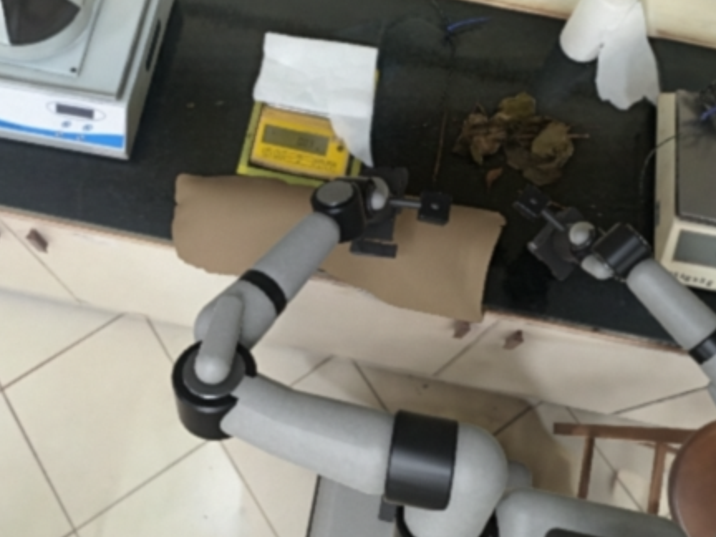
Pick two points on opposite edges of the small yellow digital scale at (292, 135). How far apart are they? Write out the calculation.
Actual span ≈ 16.2 cm
Opposite edges: (257, 132), (349, 151)
Apparent span = √((349 − 257)² + (151 − 132)²) = 94 px
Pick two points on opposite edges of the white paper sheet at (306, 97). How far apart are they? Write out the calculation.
Actual span ≈ 20.5 cm
Opposite edges: (253, 90), (372, 107)
Apparent span = √((372 − 253)² + (107 − 90)²) = 120 px
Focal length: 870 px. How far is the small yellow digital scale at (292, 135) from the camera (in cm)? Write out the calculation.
Depth = focal length × actual span / apparent span = 870 × 16.2 / 94 = 149.9 cm
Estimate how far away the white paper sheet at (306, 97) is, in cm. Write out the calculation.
Depth = focal length × actual span / apparent span = 870 × 20.5 / 120 = 148.6 cm
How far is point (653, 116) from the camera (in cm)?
158.1
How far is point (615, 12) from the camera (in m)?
1.455
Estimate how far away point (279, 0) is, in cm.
164.0
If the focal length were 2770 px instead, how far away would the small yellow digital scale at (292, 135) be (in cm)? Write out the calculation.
Depth = focal length × actual span / apparent span = 2770 × 16.2 / 94 = 477.4 cm
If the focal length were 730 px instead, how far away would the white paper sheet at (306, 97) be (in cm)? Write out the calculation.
Depth = focal length × actual span / apparent span = 730 × 20.5 / 120 = 124.7 cm
